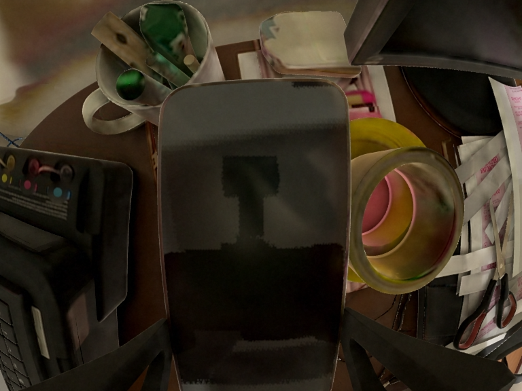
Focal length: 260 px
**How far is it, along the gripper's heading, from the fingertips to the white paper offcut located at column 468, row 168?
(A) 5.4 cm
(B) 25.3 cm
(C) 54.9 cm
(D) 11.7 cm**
D

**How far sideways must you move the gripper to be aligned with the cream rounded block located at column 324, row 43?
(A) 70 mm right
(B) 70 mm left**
A

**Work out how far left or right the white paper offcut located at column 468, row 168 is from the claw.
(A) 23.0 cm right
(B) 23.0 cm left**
A

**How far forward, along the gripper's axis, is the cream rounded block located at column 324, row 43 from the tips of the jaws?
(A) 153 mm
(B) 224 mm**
A

